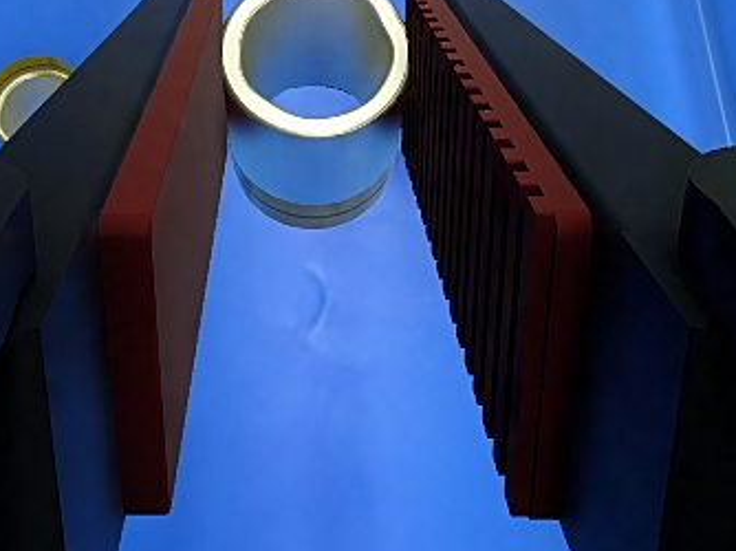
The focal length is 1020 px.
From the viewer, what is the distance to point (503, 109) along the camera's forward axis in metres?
0.08

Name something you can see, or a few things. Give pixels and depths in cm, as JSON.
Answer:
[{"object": "sleeve", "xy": [331, 179], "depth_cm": 12.7}]

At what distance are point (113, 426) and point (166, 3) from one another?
0.06m

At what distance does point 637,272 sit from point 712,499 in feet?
0.04

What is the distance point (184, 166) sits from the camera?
75 millimetres

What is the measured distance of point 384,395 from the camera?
233 millimetres

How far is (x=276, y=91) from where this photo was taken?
0.469 feet

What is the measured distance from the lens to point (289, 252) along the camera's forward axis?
0.795 ft

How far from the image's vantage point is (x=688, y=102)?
0.26 meters

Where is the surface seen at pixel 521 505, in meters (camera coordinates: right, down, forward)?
(0.009, 0.014, 0.068)

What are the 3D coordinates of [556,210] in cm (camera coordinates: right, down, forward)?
(1.0, -0.4, 5.9)

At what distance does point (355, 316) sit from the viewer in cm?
23.9

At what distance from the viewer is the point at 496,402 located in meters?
0.07
